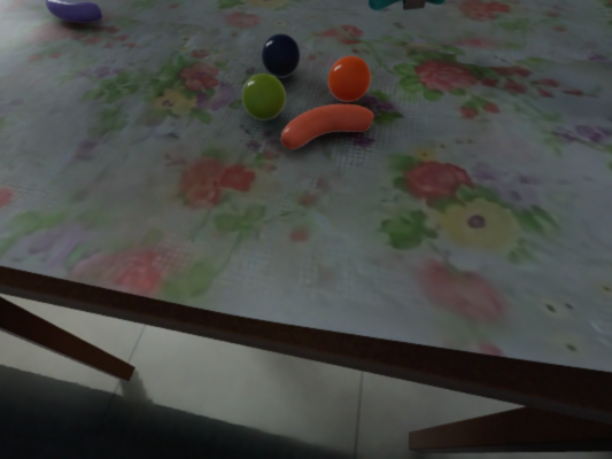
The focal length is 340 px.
Measured from the camera, the closer of the spot at 134,405 and the dark blue ball near 287,49 is the dark blue ball near 287,49.
The orange ball near 351,80 lies at a distance from the dark blue ball near 287,49 of about 6 cm.
In the comparison between the orange ball near 351,80 and the spot at 576,437, the closer to the camera is the orange ball near 351,80.
